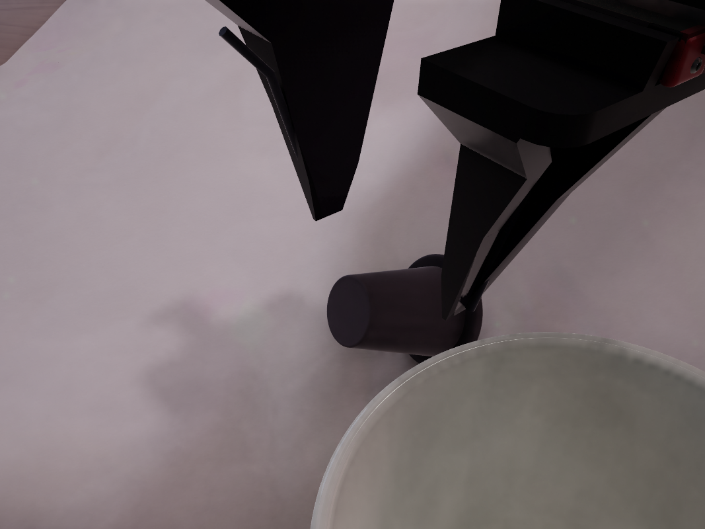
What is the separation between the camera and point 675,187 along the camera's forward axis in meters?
0.28

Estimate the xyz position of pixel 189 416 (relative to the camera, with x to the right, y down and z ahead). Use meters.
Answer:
(-0.053, 0.049, 0.215)

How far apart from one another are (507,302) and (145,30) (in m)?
0.33

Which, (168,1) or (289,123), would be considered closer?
(289,123)

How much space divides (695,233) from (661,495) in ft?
0.47

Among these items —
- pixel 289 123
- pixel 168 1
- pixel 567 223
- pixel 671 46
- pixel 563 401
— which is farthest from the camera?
pixel 168 1

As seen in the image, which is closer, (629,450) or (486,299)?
(629,450)

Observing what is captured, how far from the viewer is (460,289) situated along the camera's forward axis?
15.6 centimetres

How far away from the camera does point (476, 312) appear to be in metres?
0.21

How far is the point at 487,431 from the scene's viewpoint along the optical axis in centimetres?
14.8

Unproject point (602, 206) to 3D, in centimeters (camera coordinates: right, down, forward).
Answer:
(9.9, -2.3, 27.2)

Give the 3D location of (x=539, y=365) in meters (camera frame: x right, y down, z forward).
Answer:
(0.037, 0.020, 0.134)

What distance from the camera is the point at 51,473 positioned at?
0.19 m

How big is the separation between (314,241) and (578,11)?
0.18m

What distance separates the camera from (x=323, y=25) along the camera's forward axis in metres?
0.17

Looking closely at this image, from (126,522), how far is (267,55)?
5.05 inches

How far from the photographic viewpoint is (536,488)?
0.16m

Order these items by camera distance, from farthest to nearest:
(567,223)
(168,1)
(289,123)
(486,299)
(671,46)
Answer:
(168,1) → (567,223) → (486,299) → (289,123) → (671,46)

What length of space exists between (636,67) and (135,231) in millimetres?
243

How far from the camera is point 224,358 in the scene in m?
0.24

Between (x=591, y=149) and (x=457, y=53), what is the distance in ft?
0.16

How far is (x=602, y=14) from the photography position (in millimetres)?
101

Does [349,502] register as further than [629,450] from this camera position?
No
